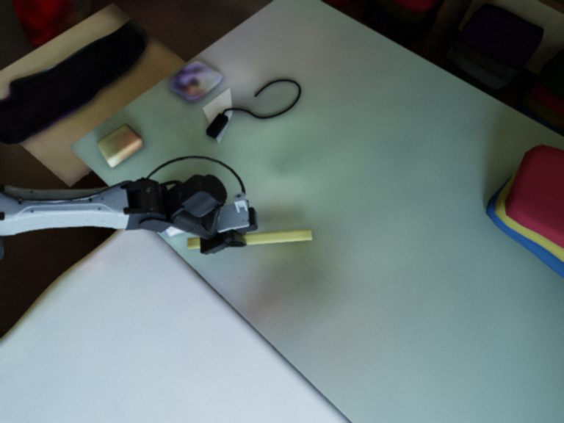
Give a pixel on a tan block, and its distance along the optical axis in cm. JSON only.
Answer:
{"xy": [117, 146], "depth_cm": 102.6}

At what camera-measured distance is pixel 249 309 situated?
0.877m

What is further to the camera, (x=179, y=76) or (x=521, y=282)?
(x=179, y=76)

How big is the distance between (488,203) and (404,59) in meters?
0.528

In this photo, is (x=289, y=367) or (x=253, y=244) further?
(x=253, y=244)

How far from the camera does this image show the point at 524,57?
5.474 feet

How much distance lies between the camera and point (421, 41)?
6.552ft

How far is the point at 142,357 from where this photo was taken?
817 millimetres

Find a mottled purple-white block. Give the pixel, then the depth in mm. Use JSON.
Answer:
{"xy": [185, 86], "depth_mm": 1150}

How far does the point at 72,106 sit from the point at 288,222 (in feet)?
2.713

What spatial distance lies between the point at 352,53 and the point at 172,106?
0.561 meters

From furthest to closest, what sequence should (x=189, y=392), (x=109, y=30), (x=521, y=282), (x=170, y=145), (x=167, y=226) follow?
1. (x=109, y=30)
2. (x=170, y=145)
3. (x=521, y=282)
4. (x=189, y=392)
5. (x=167, y=226)

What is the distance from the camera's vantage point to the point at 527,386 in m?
0.826

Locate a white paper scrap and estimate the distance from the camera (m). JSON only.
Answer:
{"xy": [220, 107], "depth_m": 1.136}

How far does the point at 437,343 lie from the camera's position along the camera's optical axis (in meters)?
0.860

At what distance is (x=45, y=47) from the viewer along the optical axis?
4.703ft

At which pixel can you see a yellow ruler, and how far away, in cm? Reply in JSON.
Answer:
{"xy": [262, 239], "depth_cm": 91.7}

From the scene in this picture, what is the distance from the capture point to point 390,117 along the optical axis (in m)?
1.148

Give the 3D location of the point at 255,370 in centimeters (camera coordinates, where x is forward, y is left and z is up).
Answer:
(82.0, 5.1, -31.3)

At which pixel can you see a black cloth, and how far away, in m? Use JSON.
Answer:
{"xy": [77, 79], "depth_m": 1.350}

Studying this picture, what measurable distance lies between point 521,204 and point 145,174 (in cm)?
86.4

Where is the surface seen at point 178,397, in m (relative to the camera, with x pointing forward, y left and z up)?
(0.789, 0.195, -0.353)
